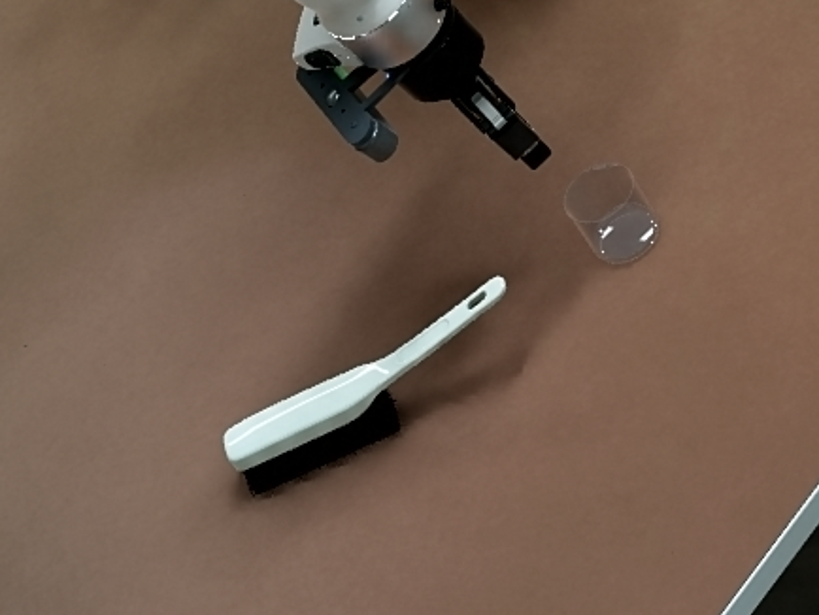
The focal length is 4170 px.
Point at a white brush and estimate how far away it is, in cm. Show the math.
Position in the image: (270, 448)
Edge pixels: (364, 365), (400, 428)
Apparent span = √((400 - 364)² + (428 - 365)²) = 73 px
Actual span ≈ 6.0 cm
Distance from the camera = focal length × actual span / apparent span = 4170 × 6.0 / 73 = 342.7 cm
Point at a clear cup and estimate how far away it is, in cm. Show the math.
Position in the image: (619, 208)
Edge pixels: (583, 171), (643, 254)
Apparent span = √((643 - 583)² + (254 - 171)²) = 102 px
Actual span ≈ 8.4 cm
Distance from the camera = focal length × actual span / apparent span = 4170 × 8.4 / 102 = 343.4 cm
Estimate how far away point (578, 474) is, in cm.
328.4
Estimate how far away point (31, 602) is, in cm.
344.3
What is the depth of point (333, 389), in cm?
336.9
